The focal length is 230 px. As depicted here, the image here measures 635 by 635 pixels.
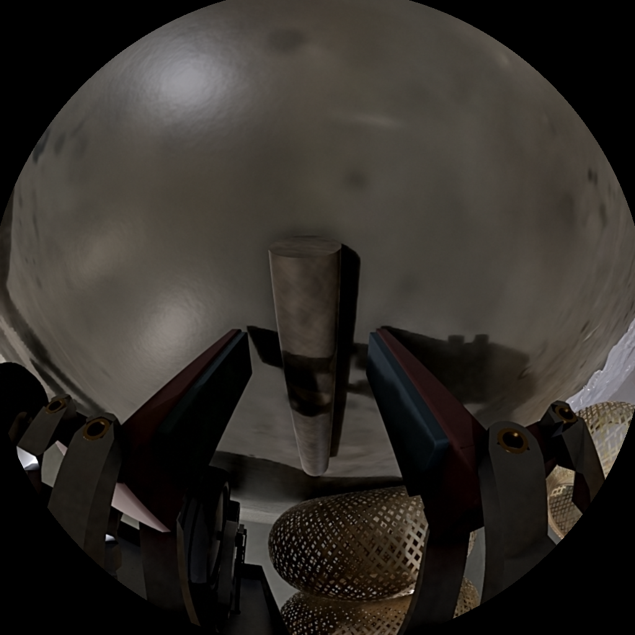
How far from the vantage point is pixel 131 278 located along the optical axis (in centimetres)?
8.1

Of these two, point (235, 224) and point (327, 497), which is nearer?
point (235, 224)

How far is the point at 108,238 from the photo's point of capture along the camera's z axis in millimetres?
68

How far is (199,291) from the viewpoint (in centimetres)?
8.6

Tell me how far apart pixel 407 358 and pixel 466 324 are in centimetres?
5.8

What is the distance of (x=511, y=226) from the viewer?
6.6 centimetres

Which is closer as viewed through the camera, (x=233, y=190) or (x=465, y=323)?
(x=233, y=190)

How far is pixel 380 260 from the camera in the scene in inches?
3.10

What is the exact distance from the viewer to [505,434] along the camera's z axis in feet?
0.078

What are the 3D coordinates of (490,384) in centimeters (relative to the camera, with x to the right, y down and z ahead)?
(12.8, 4.9, 13.0)

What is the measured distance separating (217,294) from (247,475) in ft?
0.980

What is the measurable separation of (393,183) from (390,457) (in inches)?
9.69

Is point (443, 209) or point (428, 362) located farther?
point (428, 362)

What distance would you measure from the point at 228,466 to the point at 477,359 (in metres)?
0.298

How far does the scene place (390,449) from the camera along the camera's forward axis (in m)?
0.189

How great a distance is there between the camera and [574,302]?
0.086m

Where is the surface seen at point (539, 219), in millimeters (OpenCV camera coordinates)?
(101, -45, 61)
